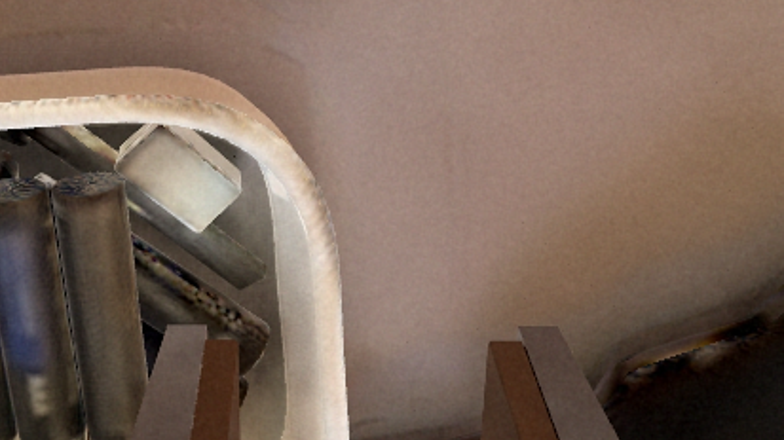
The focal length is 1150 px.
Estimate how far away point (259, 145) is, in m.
0.132
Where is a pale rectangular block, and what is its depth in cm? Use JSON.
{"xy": [183, 167], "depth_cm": 16.2}
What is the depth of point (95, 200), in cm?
15.6
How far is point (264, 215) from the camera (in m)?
0.174
